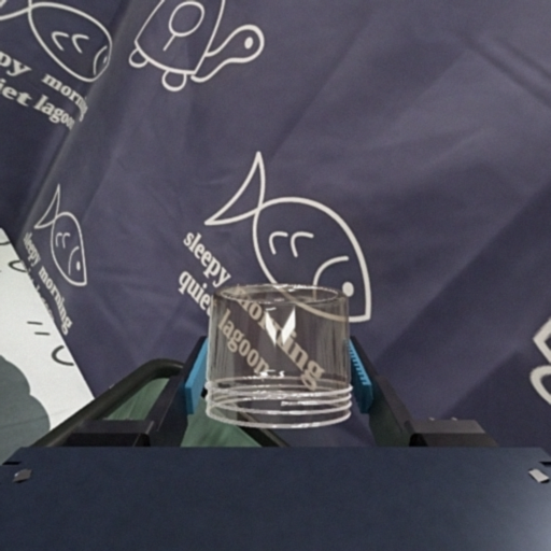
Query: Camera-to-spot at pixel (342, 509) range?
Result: 7.9 centimetres
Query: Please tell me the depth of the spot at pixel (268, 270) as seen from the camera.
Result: 38.7 centimetres
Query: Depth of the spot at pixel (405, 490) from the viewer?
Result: 8.4 centimetres
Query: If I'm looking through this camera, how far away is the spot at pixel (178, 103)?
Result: 46.5 centimetres
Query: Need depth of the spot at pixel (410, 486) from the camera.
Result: 8.5 centimetres
